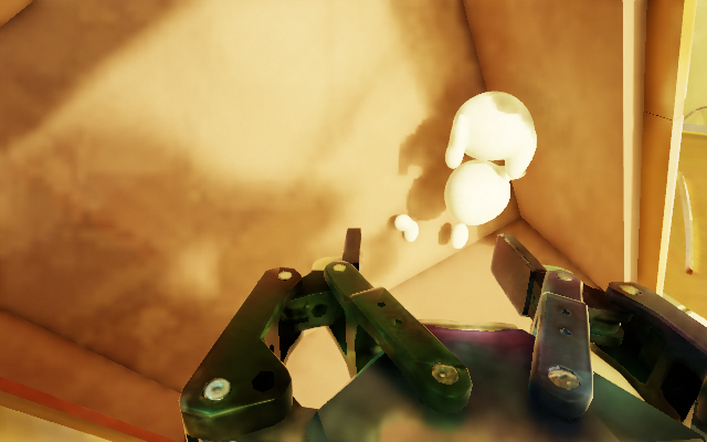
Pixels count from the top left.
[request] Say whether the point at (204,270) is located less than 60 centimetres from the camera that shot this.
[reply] yes
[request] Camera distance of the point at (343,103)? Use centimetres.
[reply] That's 22.3 centimetres.
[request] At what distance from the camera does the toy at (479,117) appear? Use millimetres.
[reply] Estimated at 181 millimetres.
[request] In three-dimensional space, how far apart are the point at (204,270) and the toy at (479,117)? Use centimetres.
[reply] 23.4 centimetres or so.
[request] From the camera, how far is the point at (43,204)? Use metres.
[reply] It's roughly 0.219 metres from the lens.
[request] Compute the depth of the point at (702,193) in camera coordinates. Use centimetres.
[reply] About 38.1 centimetres from the camera.
